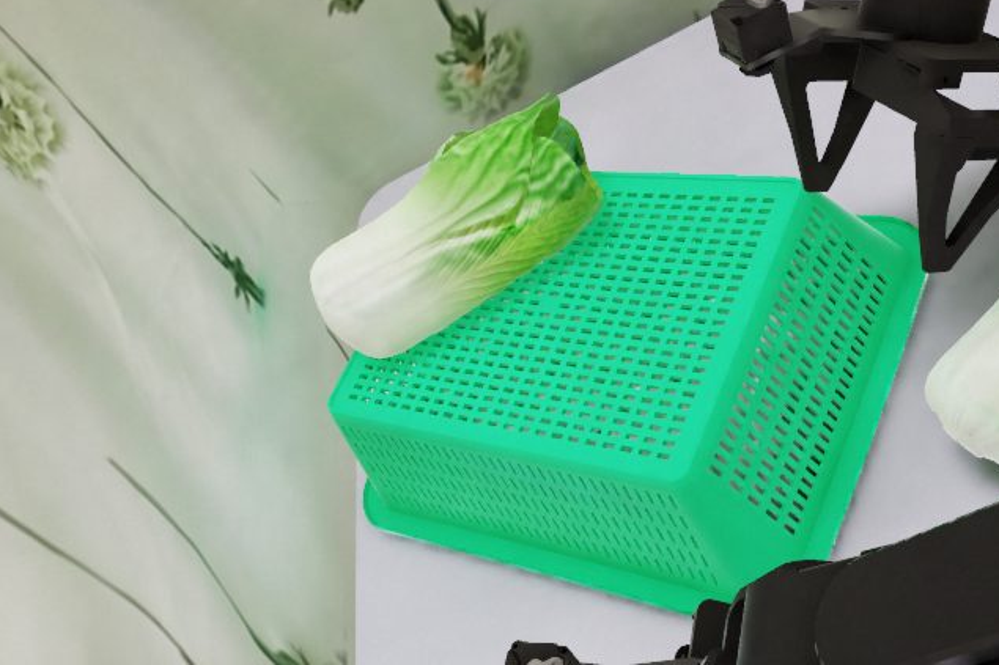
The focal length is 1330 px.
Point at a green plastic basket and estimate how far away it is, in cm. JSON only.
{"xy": [486, 481], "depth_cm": 77.2}
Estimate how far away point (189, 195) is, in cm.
88.7
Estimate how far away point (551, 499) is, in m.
0.744
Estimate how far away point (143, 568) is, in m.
0.667
